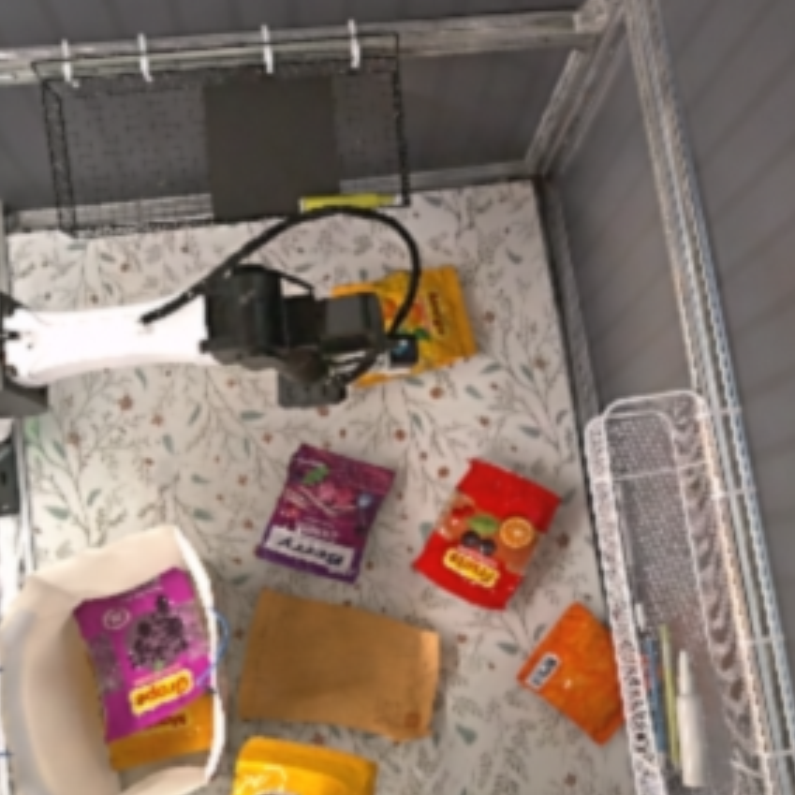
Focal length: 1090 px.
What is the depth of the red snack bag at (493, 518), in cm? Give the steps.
Actual span ≈ 17.1 cm
Endpoints: (456, 595), (516, 474)
Apparent span = √((516 − 456)² + (595 − 474)²) = 135 px
Depth = focal length × actual span / apparent span = 1090 × 17.1 / 135 = 138.1 cm
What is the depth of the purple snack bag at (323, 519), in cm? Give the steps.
Actual span ≈ 15.0 cm
Endpoints: (305, 569), (346, 458)
Apparent span = √((346 − 305)² + (569 − 458)²) = 118 px
Depth = focal length × actual span / apparent span = 1090 × 15.0 / 118 = 138.6 cm
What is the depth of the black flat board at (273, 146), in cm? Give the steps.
Actual span ≈ 13.8 cm
Endpoints: (208, 152), (336, 141)
Apparent span = √((336 − 208)² + (152 − 141)²) = 128 px
Depth = focal length × actual span / apparent span = 1090 × 13.8 / 128 = 117.5 cm
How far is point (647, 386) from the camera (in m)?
1.303
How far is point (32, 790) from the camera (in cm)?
104.5
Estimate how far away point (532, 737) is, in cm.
138.4
